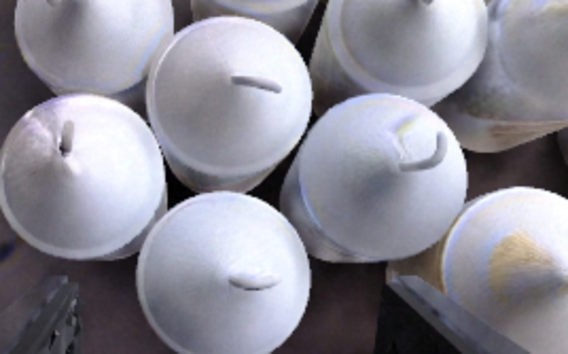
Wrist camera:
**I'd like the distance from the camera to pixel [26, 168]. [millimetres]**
94

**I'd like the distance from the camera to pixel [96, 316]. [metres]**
0.129

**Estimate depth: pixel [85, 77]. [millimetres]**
109

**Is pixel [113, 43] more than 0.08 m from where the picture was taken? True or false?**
true

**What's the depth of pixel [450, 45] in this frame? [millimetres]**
118

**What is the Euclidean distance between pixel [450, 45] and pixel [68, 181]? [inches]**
3.5

